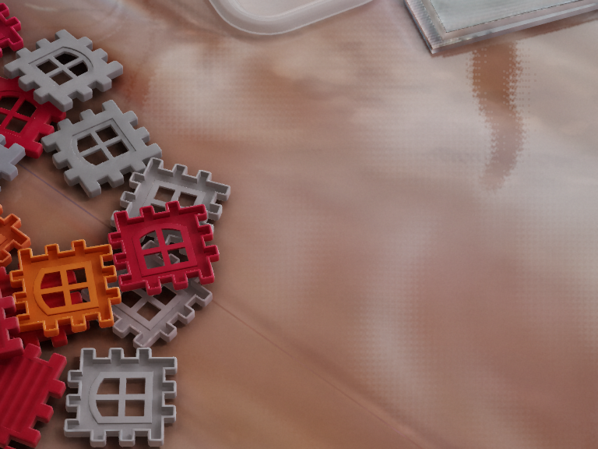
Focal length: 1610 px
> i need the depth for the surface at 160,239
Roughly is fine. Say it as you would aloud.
Eighty-five centimetres
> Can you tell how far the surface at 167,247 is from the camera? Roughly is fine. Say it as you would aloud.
Eighty-five centimetres
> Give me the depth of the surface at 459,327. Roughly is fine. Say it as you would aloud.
Eighty-three centimetres
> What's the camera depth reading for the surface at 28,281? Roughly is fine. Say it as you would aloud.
Eighty-three centimetres
